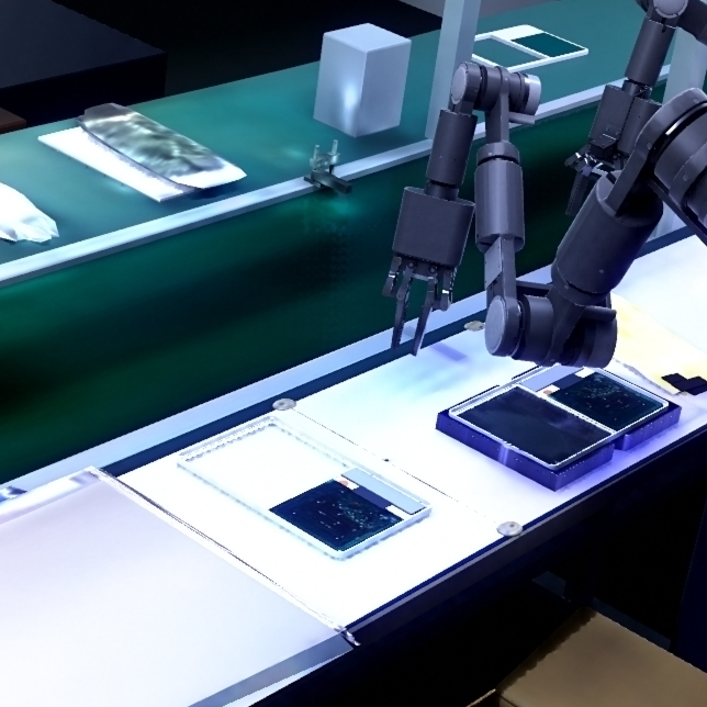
In this picture, how far from the camera is the surface at (525, 210)? 3.20 m
what's the real distance the yellow sheet at (646, 356) to the surface at (525, 210) 0.53 m
Quick one: depth of the surface at (256, 584)? 2.09 m
Q: distance between the surface at (280, 343) and the surface at (625, 200)? 0.71 m
Distance between the surface at (522, 152) and the surface at (256, 584) please 1.52 m
Depth of the yellow sheet at (646, 356) from the viewer? 2.75 m
